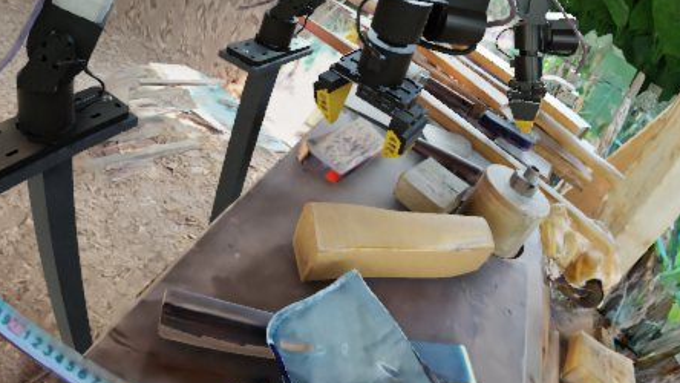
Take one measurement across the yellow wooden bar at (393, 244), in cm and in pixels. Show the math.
Physical size ≈ 6.6 cm
Endpoints: (392, 210), (394, 277)
Apparent size = sqrt((394 - 392)^2 + (277 - 210)^2) = 67 px
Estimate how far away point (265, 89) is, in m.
0.791
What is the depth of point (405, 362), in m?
0.312
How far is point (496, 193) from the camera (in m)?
0.485
